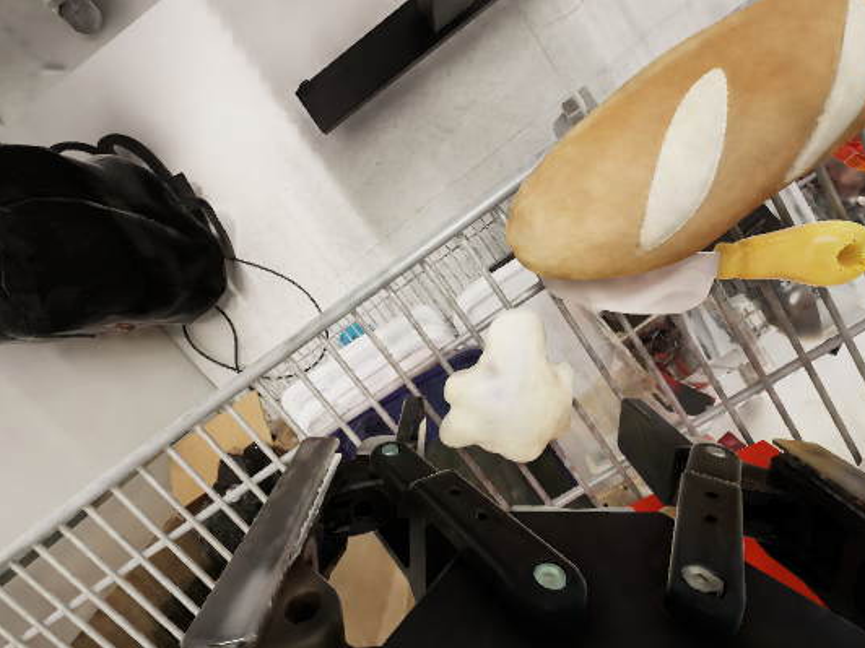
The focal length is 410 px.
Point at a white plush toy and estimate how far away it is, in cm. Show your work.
Pixel: (519, 421)
Edges: (501, 454), (519, 307)
Size in the image = sqrt((519 - 501)^2 + (454 - 307)^2) = 148 px
Real size ≈ 6.3 cm
Depth = focal length * real size / size in the image = 410 * 6.3 / 148 = 17.5 cm
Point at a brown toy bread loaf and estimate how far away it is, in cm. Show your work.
Pixel: (688, 168)
Edges: (655, 58), (760, 204)
Size in the image = sqrt((760 - 655)^2 + (204 - 58)^2) = 180 px
Real size ≈ 5.8 cm
Depth = focal length * real size / size in the image = 410 * 5.8 / 180 = 13.2 cm
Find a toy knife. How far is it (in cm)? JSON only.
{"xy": [657, 293], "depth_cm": 17.8}
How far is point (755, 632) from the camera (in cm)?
6.5
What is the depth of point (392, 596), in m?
0.184
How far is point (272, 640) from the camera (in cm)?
6.2
